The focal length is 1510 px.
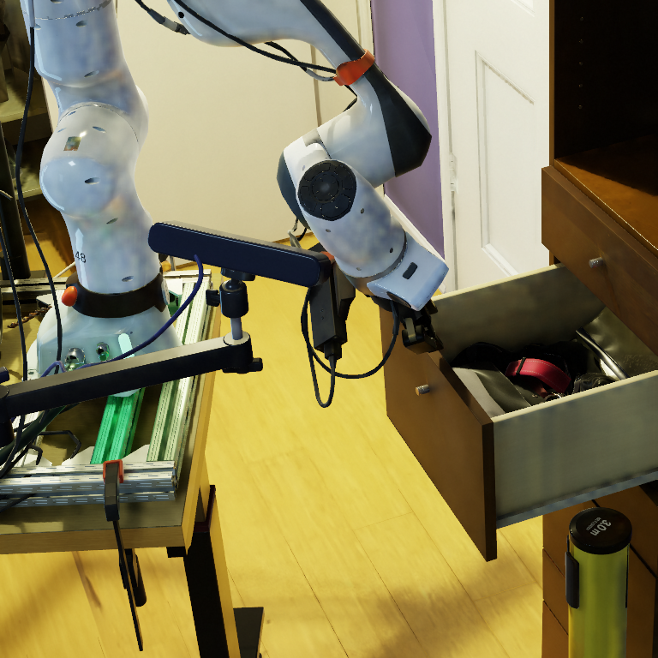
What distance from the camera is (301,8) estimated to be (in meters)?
1.688

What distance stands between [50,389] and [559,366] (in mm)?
977

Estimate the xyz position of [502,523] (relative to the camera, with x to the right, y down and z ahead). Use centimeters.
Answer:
(22.4, 25.2, 195.7)

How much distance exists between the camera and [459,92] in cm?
346.7

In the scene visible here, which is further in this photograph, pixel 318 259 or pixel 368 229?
pixel 368 229

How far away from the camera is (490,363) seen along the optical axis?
84.61 inches

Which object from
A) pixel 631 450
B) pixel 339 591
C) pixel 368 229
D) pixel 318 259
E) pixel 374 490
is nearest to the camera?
pixel 318 259

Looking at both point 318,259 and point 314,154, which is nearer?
point 318,259

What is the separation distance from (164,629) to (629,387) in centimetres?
135.6

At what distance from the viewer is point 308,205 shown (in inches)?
65.52

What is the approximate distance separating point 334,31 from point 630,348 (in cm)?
71.8

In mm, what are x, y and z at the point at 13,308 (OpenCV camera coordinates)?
(-489, -33, 2345)

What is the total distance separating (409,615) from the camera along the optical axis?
2936mm

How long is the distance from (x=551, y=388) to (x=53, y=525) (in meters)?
0.740

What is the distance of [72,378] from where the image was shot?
4.619 ft

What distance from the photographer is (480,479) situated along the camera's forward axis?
6.228 ft

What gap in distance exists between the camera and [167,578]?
121.39 inches
